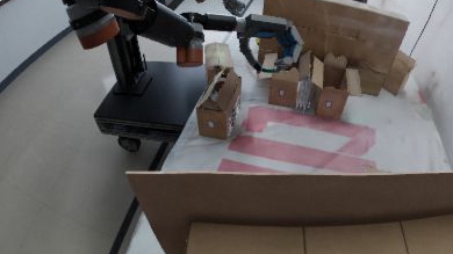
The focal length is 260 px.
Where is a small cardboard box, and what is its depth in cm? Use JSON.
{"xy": [220, 129], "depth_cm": 91.7}
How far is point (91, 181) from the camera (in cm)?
125.8
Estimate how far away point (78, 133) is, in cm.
149.7
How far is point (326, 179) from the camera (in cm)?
37.7
